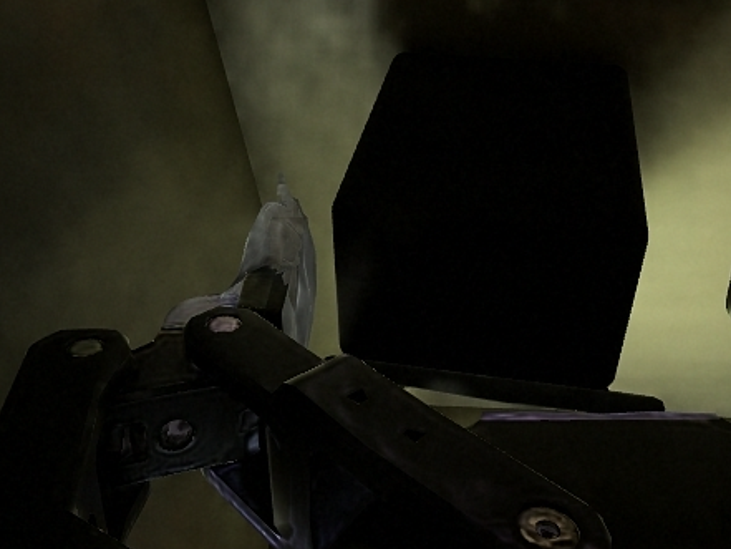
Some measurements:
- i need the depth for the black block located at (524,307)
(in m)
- roughly 0.163 meters
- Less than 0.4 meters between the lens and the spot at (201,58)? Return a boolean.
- true
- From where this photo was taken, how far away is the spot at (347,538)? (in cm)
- roughly 8.7 centimeters
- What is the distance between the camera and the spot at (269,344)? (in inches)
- roughly 4.4 inches
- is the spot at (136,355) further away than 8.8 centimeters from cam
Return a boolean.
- true
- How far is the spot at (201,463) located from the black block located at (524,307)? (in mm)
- roughly 74 millimeters
